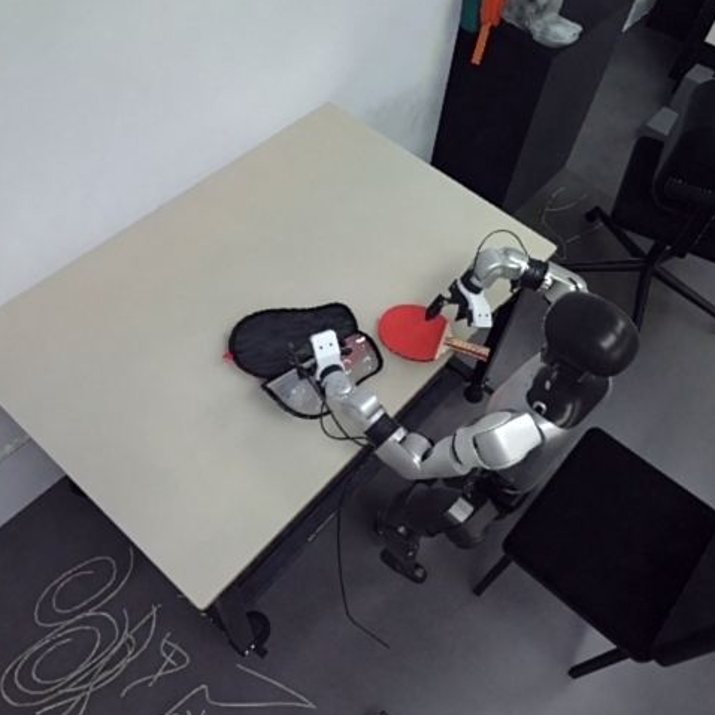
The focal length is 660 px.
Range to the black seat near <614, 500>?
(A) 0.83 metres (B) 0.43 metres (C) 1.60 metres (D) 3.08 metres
(C) 1.60 metres

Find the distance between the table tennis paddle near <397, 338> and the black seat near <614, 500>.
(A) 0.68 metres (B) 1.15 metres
(A) 0.68 metres

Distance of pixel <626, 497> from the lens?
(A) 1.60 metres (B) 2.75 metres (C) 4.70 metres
(A) 1.60 metres

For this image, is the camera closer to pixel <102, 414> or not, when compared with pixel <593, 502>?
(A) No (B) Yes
(B) Yes

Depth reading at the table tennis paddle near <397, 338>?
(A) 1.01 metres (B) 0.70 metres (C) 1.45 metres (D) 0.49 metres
(C) 1.45 metres

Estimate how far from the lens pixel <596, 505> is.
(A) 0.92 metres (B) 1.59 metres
(B) 1.59 metres

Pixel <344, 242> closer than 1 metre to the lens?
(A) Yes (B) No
(B) No

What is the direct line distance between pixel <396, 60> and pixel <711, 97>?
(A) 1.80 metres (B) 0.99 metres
(B) 0.99 metres

